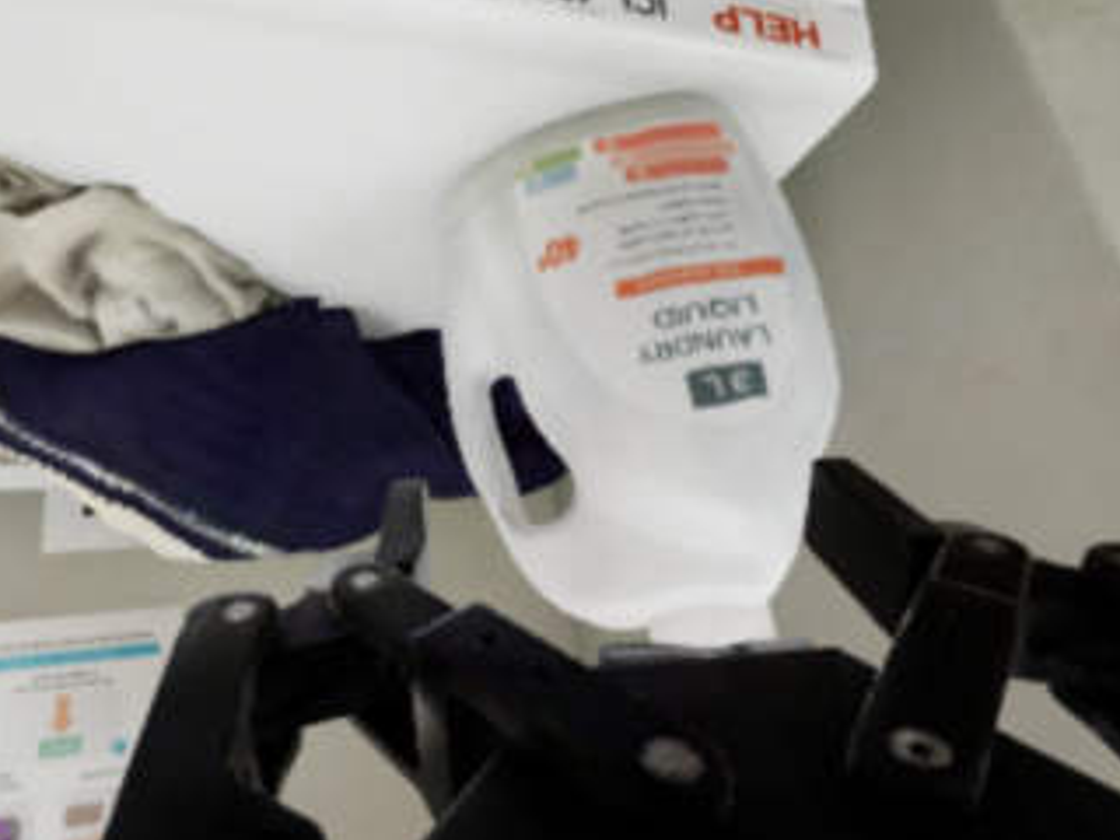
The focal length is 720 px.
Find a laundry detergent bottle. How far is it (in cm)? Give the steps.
Position in the image: (705, 257)
Edge pixels: (451, 419), (832, 343)
Apparent size = √((832 − 451)² + (419 − 343)²) = 389 px
Real size ≈ 18.0 cm
Distance = focal length × real size / apparent size = 720 × 18.0 / 389 = 33.3 cm
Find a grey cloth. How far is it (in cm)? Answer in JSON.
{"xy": [22, 225], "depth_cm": 33.6}
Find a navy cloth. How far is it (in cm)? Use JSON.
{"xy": [253, 418], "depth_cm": 44.3}
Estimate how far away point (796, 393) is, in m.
0.299
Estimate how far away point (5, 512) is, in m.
0.878
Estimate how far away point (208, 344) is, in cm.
43.1
